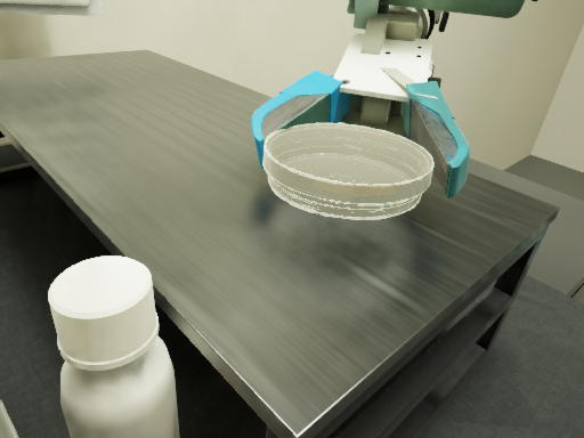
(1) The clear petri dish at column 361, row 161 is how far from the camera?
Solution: Roughly 9.4 inches.
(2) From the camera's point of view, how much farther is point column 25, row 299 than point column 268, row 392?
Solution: Roughly 9.3 inches.
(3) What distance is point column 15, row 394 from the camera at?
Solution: Roughly 12.0 inches.
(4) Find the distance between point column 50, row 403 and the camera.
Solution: Roughly 11.9 inches.
